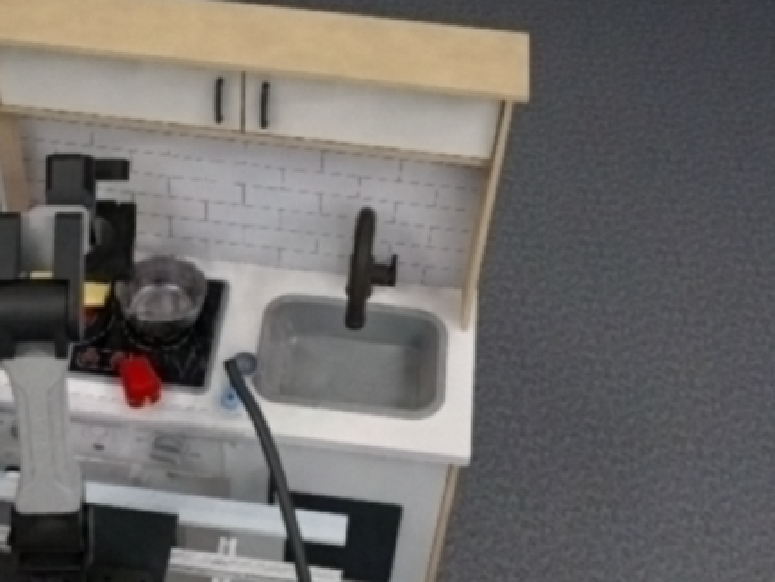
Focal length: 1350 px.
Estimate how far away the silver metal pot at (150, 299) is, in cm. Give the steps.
Real span ~ 11.9 cm
Opposite edges: (134, 328), (190, 260)
Apparent span = sqrt((190 - 134)**2 + (328 - 260)**2) = 88 px
Depth = focal length * real span / apparent span = 1350 * 11.9 / 88 = 182.6 cm
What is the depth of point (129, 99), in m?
1.590
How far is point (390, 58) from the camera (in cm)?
149.2
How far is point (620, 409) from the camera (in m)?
2.508
